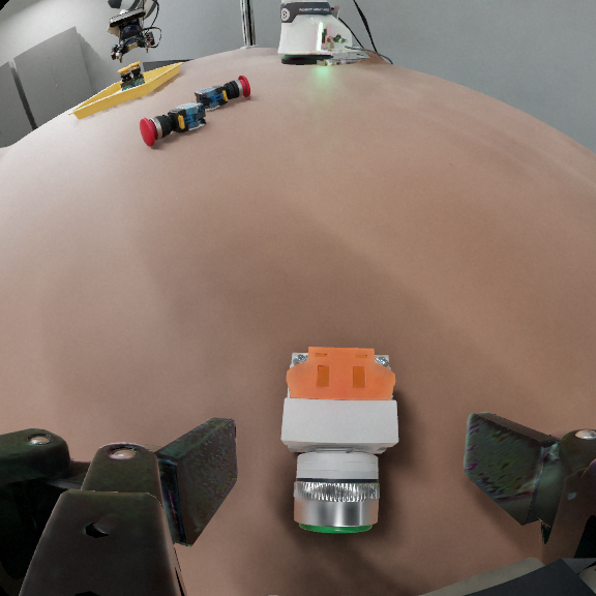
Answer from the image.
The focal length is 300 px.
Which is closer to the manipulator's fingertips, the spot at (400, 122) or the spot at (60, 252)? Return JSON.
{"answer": "spot at (60, 252)"}
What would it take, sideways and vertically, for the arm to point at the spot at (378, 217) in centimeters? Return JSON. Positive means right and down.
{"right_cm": 2.6, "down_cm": -11.4}
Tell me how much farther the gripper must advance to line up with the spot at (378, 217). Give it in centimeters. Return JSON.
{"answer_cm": 9.1}
